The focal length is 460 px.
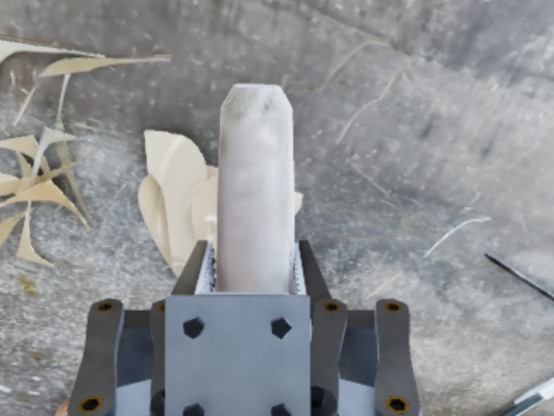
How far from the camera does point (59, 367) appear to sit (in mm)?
340

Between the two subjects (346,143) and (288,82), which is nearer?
(288,82)

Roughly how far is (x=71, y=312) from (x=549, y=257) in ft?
1.11

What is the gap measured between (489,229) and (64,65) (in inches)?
11.02

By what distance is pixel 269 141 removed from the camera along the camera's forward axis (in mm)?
166

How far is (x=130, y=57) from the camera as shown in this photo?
0.787 feet

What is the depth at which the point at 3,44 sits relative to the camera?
228 millimetres

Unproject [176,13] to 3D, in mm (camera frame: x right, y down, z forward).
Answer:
(-50, -97, 232)

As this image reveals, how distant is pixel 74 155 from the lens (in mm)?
262

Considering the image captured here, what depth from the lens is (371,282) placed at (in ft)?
1.08

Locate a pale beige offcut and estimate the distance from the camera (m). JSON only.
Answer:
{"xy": [28, 147], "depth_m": 0.253}

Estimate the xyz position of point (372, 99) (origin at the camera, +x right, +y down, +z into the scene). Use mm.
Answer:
(54, -61, 265)

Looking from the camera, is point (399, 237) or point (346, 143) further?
point (399, 237)

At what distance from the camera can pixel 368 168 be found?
286 millimetres

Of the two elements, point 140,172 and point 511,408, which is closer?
point 140,172

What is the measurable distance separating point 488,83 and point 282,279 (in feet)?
0.56

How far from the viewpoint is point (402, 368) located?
0.13 m

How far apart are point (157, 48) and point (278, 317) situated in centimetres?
19.5
